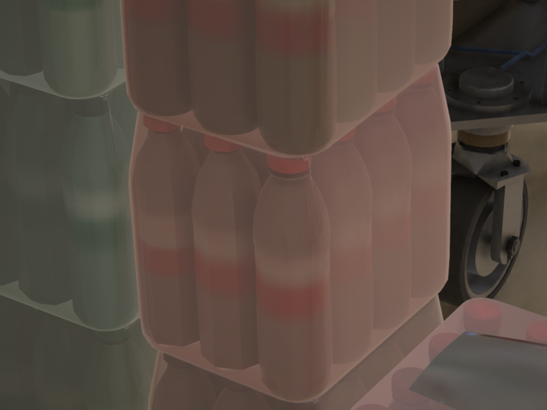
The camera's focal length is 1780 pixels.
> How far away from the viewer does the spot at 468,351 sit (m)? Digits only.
1.49
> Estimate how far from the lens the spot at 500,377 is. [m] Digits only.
1.45
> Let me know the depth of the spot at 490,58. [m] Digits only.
1.92
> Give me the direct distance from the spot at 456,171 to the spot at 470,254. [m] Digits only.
0.09
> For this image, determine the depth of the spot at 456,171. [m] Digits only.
1.86
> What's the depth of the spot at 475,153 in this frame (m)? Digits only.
1.85
